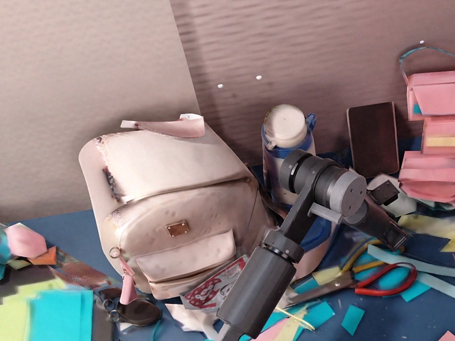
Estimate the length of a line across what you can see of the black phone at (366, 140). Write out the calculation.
Physical size ≈ 7.4 cm
Endpoints: (350, 143), (397, 137)
Apparent size = √((397 - 350)² + (143 - 137)²) = 47 px
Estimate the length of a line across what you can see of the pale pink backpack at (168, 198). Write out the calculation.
Physical size ≈ 23.3 cm
Endpoints: (99, 235), (241, 160)
Apparent size = √((241 - 99)² + (235 - 160)²) = 161 px
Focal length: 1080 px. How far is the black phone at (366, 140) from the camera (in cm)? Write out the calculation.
Depth = focal length × physical size / apparent size = 1080 × 7.4 / 47 = 170.0 cm
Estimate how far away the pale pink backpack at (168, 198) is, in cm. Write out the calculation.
Depth = focal length × physical size / apparent size = 1080 × 23.3 / 161 = 156.3 cm
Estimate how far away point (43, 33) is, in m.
1.44
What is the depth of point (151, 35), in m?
1.46
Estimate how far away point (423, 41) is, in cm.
157.2
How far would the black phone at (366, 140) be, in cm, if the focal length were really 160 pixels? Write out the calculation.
Depth = focal length × physical size / apparent size = 160 × 7.4 / 47 = 25.2 cm
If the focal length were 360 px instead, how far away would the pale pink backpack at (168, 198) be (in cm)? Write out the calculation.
Depth = focal length × physical size / apparent size = 360 × 23.3 / 161 = 52.1 cm
